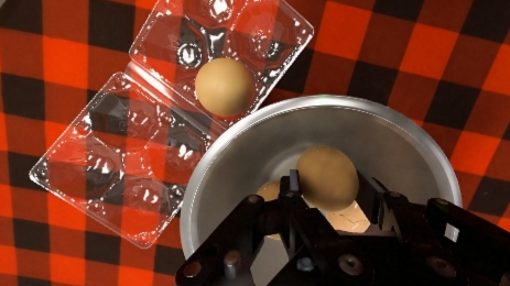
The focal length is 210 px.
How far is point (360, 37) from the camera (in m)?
0.188
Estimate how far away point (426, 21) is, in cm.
18.5
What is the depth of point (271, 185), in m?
0.188
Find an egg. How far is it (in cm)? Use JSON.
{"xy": [329, 165], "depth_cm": 13.7}
